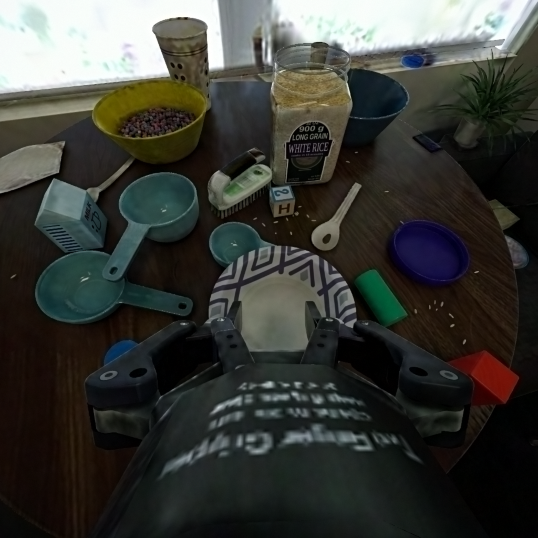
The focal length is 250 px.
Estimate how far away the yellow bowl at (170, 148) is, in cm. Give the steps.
Real span ≈ 17.0 cm
Edge pixels: (94, 106), (201, 130)
Span in the image = √((201 − 94)² + (130 − 106)²) = 110 px
Depth = focal length × real span ÷ span in the image = 250 × 17.0 ÷ 110 = 38.6 cm
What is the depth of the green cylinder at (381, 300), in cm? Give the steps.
Real span ≈ 6.3 cm
Edge pixels: (363, 273), (396, 322)
Span in the image = √((396 − 363)² + (322 − 273)²) = 59 px
Depth = focal length × real span ÷ span in the image = 250 × 6.3 ÷ 59 = 26.7 cm
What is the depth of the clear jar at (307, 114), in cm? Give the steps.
Real span ≈ 9.8 cm
Edge pixels: (270, 114), (349, 115)
Span in the image = √((349 − 270)² + (115 − 114)²) = 79 px
Depth = focal length × real span ÷ span in the image = 250 × 9.8 ÷ 79 = 31.0 cm
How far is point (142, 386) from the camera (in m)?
0.089
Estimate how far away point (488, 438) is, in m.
1.133
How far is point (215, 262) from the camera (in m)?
0.328
